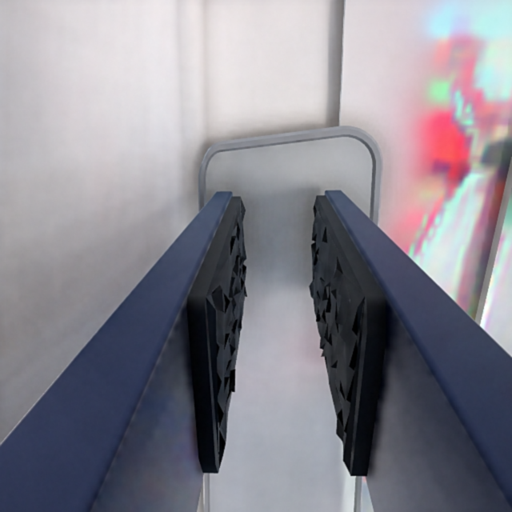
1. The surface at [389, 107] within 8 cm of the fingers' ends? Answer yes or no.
yes
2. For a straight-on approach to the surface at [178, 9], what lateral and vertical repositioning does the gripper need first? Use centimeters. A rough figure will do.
2 cm left and 5 cm up
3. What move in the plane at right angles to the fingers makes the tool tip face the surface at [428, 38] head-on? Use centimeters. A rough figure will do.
3 cm right and 4 cm up
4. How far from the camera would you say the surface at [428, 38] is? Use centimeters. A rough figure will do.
8 cm
